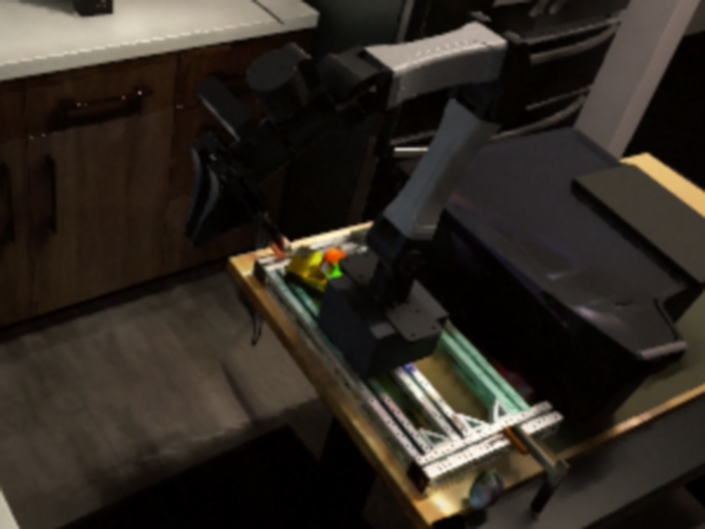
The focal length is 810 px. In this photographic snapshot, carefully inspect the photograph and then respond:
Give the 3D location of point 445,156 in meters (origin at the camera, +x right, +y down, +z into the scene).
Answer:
(0.125, -0.147, 1.122)

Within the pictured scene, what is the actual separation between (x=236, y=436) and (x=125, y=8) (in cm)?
110.2

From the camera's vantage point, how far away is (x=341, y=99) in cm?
91.0

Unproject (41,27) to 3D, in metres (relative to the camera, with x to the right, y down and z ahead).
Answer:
(-0.692, -0.529, 1.735)

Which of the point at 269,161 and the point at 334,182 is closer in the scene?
the point at 269,161

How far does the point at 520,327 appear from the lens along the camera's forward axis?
4.503 feet

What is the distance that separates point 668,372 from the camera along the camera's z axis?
151.2 cm

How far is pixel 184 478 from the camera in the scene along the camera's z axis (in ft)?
6.376

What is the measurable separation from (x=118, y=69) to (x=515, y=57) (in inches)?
43.00

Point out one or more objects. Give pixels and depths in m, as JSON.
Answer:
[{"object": "dark grey rectangular panel", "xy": [696, 262], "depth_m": 1.410}, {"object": "wooden cabinet door", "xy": [106, 245], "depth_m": 2.121}, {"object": "drawer", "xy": [156, 83], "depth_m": 1.898}]

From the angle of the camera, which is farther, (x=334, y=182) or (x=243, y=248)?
(x=243, y=248)

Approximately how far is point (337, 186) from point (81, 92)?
78.2 cm

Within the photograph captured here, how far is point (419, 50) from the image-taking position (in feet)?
3.174

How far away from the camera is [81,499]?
1843 mm

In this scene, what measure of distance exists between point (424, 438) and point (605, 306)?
0.350 metres

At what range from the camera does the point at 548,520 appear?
4.079 feet

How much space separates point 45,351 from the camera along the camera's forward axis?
2.146 meters

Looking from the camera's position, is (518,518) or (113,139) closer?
(518,518)
